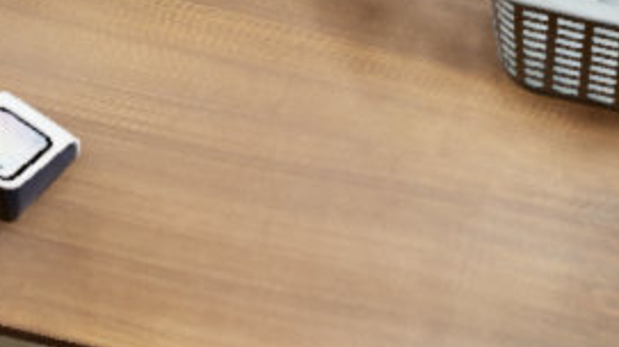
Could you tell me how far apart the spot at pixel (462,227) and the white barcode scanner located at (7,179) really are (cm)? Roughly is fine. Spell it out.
forty-four centimetres

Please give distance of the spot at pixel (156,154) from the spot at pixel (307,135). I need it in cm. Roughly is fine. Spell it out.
fifteen centimetres

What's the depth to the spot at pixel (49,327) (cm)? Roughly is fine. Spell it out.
four hundred thirty centimetres

